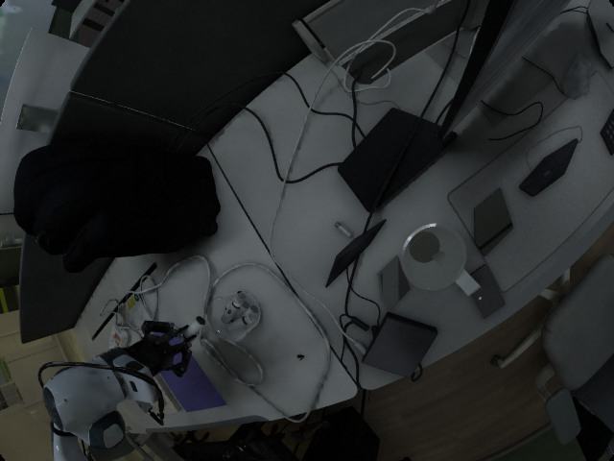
Prompt: The spot at (111, 203): more than 10 cm from the lens or not?
1) Yes
2) No
Response: 1

Prompt: From where this photo was taken, how far away is the spot at (544, 328)?
1) 34.5 cm
2) 63.1 cm
Response: 2

Prompt: Depth of the spot at (101, 218) from the viewer?
1) 15.3 cm
2) 33.0 cm
Response: 2

Prompt: Is the spot at (188, 15) nearer to the camera than the spot at (569, 225), or the other way round?
1) the spot at (188, 15)
2) the spot at (569, 225)
Response: 1

Prompt: Find the depth of the spot at (279, 411).
1) 61.0 cm
2) 109.4 cm
Response: 1

